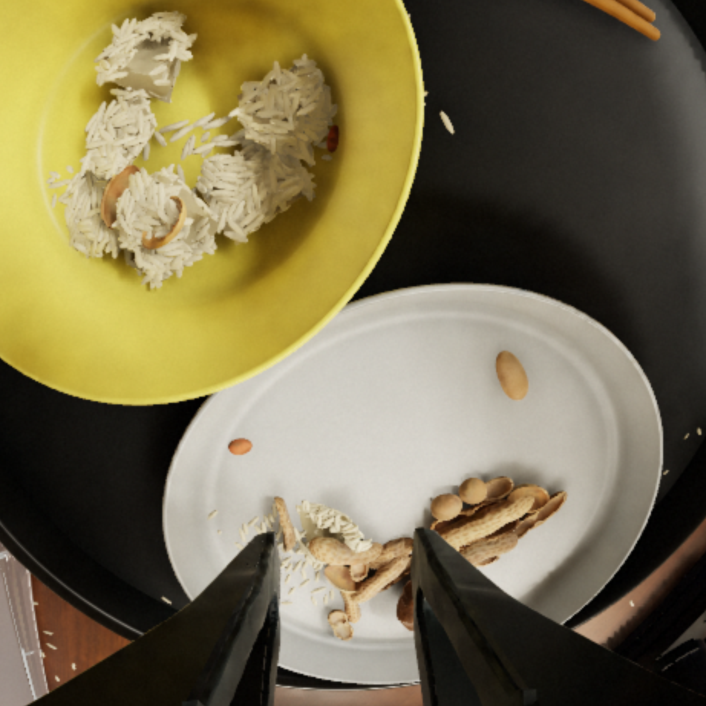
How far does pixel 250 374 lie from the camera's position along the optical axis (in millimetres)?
88

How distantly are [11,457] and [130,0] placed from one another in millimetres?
172

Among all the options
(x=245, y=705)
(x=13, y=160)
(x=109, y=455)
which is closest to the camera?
(x=245, y=705)

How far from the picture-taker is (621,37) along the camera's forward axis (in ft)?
0.351

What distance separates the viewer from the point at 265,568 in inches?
2.80

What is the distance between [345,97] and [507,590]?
20.6cm

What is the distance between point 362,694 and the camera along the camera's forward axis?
8.66 inches

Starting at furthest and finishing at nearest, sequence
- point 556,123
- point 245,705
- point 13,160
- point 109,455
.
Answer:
point 109,455
point 556,123
point 13,160
point 245,705

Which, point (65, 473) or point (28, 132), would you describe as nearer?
point (28, 132)

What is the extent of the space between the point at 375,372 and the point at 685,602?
263mm

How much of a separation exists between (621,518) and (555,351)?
86 millimetres

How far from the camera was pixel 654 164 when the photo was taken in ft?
0.403

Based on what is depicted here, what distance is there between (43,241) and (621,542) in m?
0.241

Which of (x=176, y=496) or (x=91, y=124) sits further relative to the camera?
(x=176, y=496)

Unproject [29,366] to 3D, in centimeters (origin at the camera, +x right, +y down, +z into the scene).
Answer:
(-7.4, 0.3, 8.5)

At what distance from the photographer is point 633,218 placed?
12.9 centimetres

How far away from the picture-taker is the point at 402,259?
0.130 metres

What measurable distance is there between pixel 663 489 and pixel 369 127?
20.2 cm

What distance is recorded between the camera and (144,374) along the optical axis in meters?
0.095

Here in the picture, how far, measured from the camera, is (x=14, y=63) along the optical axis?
7.9 cm

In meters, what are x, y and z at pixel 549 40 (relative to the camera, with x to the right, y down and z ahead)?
(0.062, -0.097, 0.108)

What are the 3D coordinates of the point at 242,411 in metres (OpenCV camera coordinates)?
(-0.035, 0.018, 0.139)

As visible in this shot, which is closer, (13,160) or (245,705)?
(245,705)
